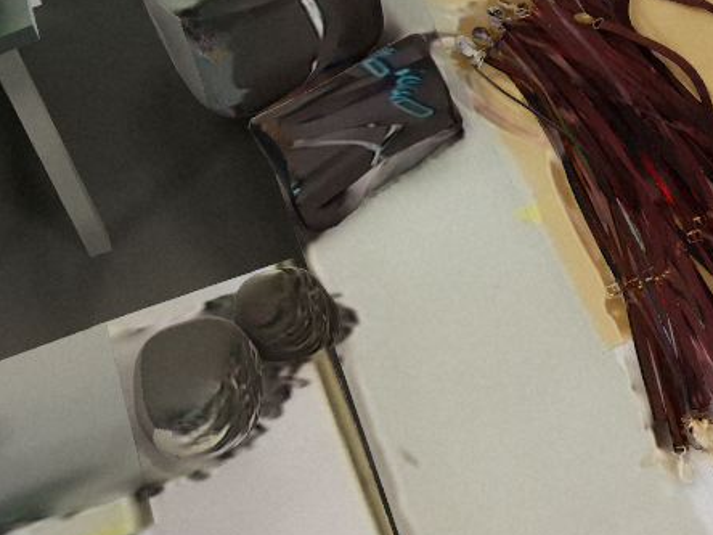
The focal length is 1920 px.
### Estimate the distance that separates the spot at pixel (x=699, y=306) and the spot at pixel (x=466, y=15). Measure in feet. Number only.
3

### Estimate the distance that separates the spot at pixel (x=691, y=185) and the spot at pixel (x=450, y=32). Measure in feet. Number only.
2

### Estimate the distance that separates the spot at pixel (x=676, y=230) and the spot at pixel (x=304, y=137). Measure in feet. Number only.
2

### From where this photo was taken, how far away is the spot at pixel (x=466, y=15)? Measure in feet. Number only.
11

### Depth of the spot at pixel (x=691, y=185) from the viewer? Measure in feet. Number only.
10

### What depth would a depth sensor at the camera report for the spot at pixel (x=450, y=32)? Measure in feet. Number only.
11

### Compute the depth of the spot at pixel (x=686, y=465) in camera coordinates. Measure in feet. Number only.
9

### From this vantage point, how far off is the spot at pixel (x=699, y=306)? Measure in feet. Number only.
10

